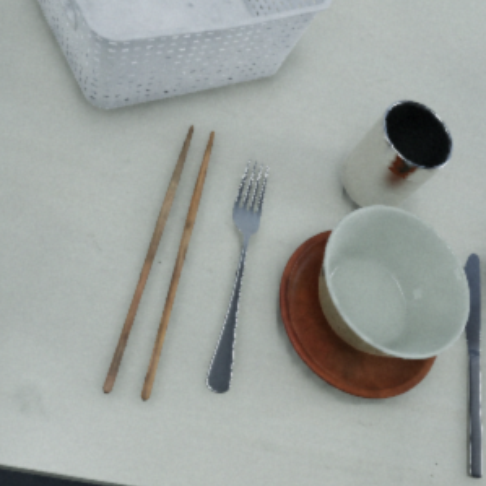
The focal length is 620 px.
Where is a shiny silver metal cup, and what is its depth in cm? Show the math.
Location: (392, 164)
Endpoints: (352, 199), (437, 115)
Apparent size = √((437 - 352)² + (199 - 115)²) = 120 px
Real size ≈ 9.7 cm
Depth = focal length × real size / apparent size = 620 × 9.7 / 120 = 50.1 cm
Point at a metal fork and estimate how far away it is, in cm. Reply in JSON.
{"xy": [239, 216], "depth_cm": 51.1}
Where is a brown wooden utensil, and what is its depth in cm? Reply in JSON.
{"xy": [160, 220], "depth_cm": 48.1}
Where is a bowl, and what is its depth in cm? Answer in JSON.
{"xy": [384, 299], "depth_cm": 51.4}
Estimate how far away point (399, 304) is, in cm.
51.7
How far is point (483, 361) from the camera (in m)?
0.550
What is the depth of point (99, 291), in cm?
45.2
